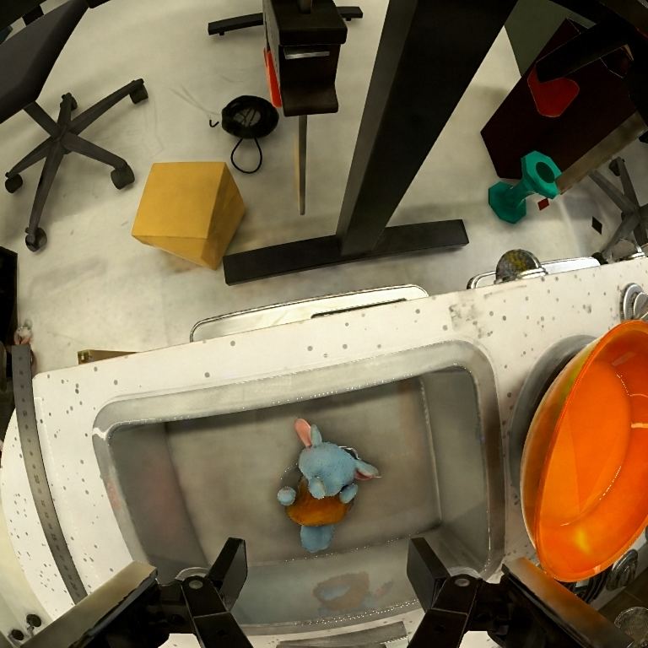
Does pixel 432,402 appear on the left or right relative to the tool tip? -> Right.
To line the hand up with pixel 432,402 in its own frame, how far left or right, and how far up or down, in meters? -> Right 0.079m, up 0.060m.
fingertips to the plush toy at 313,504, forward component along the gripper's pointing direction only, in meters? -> About 0.076m.
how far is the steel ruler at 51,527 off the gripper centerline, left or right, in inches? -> Left 8.2in.
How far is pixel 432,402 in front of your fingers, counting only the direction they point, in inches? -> About 3.6in.
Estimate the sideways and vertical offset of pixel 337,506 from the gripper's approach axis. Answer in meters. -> Right 0.008m, down 0.013m.
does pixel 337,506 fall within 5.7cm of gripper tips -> No.
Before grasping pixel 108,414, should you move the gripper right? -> No.
